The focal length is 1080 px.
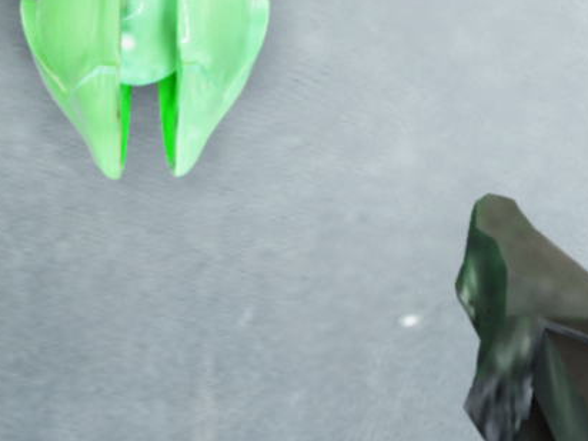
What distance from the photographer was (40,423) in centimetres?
22.4

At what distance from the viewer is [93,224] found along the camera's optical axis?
0.198 meters

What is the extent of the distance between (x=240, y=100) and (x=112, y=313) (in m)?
0.052

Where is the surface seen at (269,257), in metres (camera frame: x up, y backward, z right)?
(-0.007, -0.206, -0.005)

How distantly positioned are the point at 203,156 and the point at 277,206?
1.7cm

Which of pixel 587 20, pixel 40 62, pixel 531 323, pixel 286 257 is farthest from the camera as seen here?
pixel 286 257

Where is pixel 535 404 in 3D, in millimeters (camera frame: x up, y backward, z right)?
(-21, -124, 27)

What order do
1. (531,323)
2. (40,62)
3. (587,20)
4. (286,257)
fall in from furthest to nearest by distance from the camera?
(286,257) > (587,20) > (40,62) > (531,323)

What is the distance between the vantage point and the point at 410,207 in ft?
0.664

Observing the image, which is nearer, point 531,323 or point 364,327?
point 531,323

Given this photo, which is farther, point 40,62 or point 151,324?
point 151,324

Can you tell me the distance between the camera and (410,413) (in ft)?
0.760

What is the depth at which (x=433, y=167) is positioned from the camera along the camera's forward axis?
19.8cm

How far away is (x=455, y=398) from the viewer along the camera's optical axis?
9.08 inches

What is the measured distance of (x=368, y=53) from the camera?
184mm

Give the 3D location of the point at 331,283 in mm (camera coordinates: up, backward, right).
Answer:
(-12, -211, 7)

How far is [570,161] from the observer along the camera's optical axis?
0.657 ft

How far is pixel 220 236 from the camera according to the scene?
0.202 meters

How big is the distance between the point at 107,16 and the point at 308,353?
0.096m

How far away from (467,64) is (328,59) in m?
0.024

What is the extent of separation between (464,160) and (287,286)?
0.137 ft

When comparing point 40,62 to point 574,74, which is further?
point 574,74
